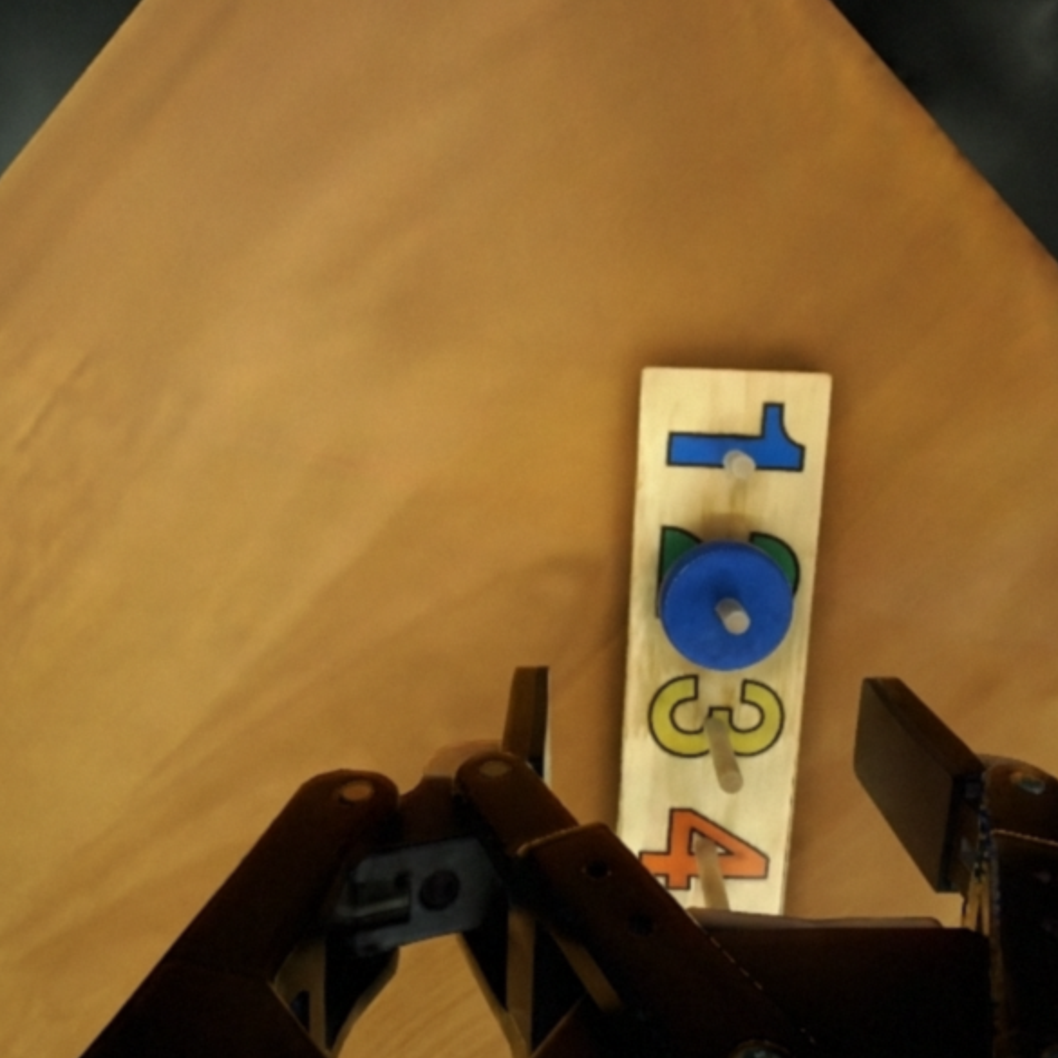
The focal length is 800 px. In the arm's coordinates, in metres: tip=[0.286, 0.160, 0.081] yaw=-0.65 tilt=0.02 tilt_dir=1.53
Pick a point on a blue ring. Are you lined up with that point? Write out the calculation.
Blue ring: at (702, 586)
Spot straight below the gripper: (664, 612)
Error right in the picture ≈ 0.010 m
Error up in the picture ≈ 0.008 m
Picture right, in the arm's axes = (cos(yaw), sin(yaw)) = (cos(-0.65), sin(-0.65)) = (0.796, -0.605)
Picture up, in the arm's axes = (-sin(yaw), cos(yaw)) = (0.605, 0.796)
Move = error right * picture right + error up * picture up = 0.010 * (0.796, -0.605) + 0.008 * (0.605, 0.796) = (0.013, 0.000) m
Target = tip + move = (0.286, 0.160) + (0.013, 0.000) = (0.299, 0.160) m
Length of the move = sqrt(0.013^2 + 0.000^2) = 0.013 m
Lined up (within 0.02 m)? 0.013 < 0.02, so yes
